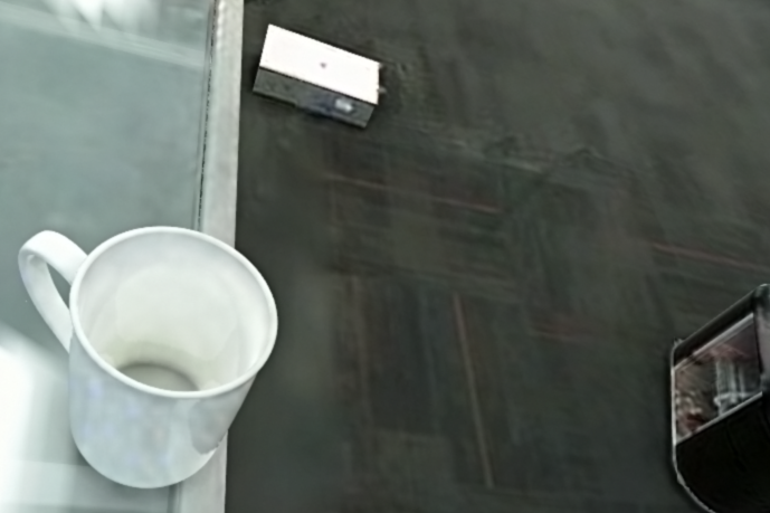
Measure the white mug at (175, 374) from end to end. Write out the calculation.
Real span ~ 12.2 cm
Edge pixels: (129, 231), (204, 464)
Span in the image = sqrt((204 - 129)**2 + (464 - 231)**2) = 245 px
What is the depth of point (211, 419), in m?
0.307
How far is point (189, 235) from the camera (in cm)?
32.2
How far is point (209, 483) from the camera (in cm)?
39.1
